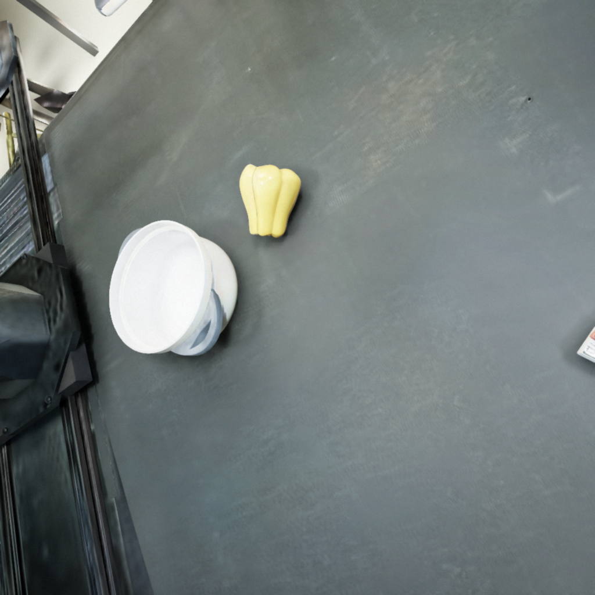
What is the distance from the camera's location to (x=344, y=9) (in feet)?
1.16

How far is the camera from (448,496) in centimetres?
25.6

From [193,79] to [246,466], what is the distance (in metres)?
0.42

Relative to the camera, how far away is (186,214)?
0.41m

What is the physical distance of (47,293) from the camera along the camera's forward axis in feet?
1.48

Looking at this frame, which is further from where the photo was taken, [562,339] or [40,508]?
[40,508]

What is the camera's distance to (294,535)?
30.4 centimetres

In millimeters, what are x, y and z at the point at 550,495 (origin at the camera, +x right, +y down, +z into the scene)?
(151, 118, 230)

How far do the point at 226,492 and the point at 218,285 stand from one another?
18.3cm

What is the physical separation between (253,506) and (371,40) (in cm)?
41.1

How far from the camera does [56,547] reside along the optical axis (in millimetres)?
443

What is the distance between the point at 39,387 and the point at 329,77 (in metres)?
0.45

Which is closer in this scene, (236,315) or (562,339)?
(562,339)

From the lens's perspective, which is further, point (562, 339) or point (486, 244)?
point (486, 244)

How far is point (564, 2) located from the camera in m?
0.26

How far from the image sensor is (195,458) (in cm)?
36.2

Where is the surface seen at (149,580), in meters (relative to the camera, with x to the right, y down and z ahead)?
(-0.142, 0.271, 0.370)
